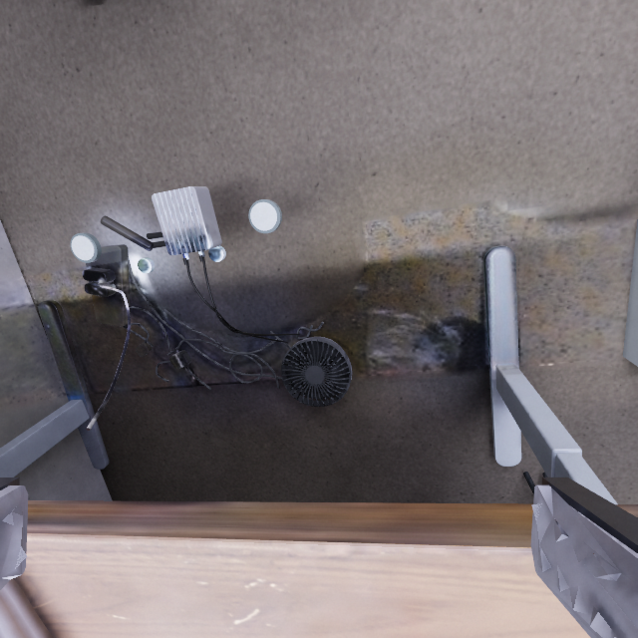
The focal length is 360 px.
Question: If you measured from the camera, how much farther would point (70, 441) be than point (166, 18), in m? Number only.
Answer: 0.420

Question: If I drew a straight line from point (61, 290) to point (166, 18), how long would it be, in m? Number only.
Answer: 0.848

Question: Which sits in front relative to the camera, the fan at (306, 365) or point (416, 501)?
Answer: fan at (306, 365)

